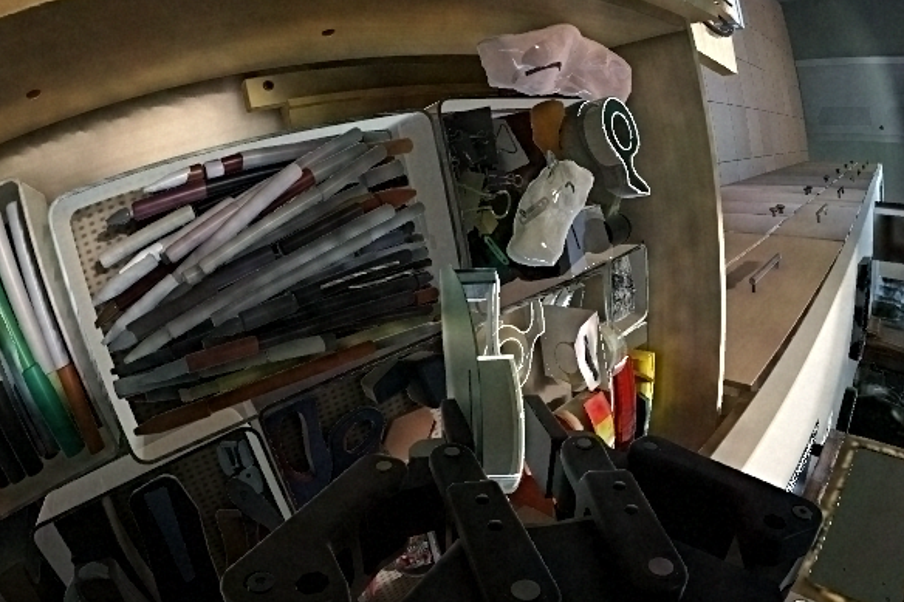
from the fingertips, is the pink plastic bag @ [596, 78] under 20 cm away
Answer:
Nope
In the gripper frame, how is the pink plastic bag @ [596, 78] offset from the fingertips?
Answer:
Right 12.9 cm, up 19.4 cm, forward 20.8 cm
